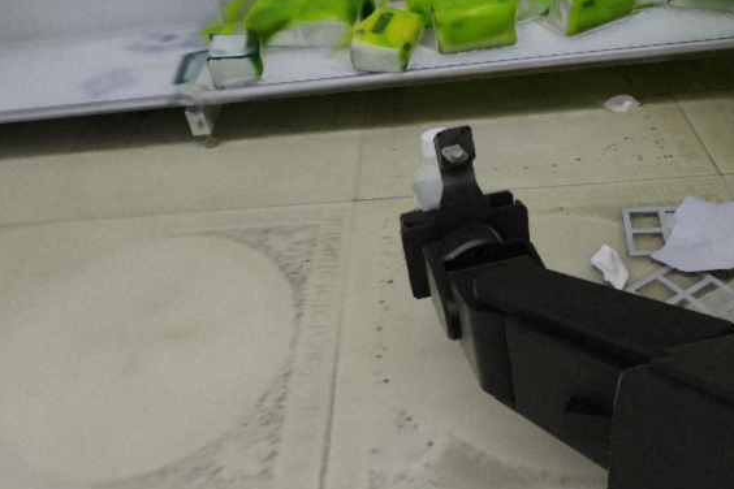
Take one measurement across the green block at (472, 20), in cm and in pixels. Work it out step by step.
Actual size ≈ 11.6 cm
Edges: (433, 26), (515, 14)
Apparent size = √((515 - 433)² + (26 - 14)²) = 83 px
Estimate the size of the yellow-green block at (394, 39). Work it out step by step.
Actual size ≈ 10.9 cm
Edges: (351, 39), (421, 39)
Apparent size = 421 - 351 = 70 px
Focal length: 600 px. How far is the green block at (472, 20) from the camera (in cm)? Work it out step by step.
Depth = focal length × actual size / apparent size = 600 × 11.6 / 83 = 83.9 cm
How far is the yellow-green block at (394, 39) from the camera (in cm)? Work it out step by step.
Depth = focal length × actual size / apparent size = 600 × 10.9 / 70 = 93.4 cm
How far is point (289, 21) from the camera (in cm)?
95.5
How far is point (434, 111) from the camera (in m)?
1.032
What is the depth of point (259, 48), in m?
0.931
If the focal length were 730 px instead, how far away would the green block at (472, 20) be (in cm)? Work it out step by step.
Depth = focal length × actual size / apparent size = 730 × 11.6 / 83 = 102.0 cm
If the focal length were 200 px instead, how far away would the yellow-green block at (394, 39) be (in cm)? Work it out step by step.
Depth = focal length × actual size / apparent size = 200 × 10.9 / 70 = 31.1 cm
